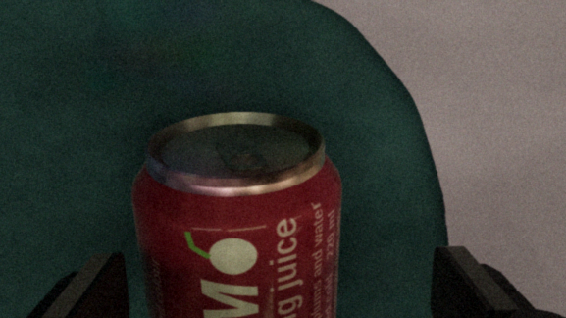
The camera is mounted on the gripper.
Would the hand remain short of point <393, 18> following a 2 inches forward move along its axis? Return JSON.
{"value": false}
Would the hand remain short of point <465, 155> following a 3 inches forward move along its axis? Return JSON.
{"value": false}
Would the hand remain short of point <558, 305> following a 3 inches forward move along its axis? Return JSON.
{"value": false}
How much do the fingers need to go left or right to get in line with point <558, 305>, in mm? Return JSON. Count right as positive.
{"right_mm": 110}
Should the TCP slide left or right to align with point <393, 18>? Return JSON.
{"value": "right"}
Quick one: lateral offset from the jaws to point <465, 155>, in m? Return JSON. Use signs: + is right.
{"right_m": 0.064}
